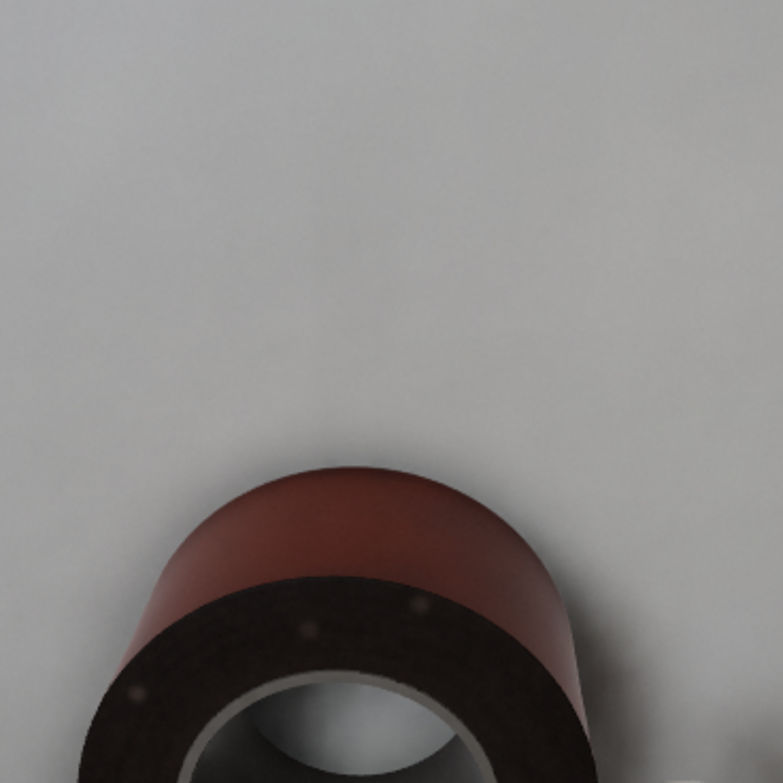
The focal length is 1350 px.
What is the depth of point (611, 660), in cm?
13.9
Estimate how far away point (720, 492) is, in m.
0.133
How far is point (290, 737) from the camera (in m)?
0.141
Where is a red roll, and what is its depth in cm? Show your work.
Position in the image: (479, 611)
Endpoints: (92, 722), (586, 722)
Span in pixels = 586 - 92 = 494 px
Actual span ~ 4.1 cm
Depth = focal length * actual span / span in pixels = 1350 * 4.1 / 494 = 11.2 cm
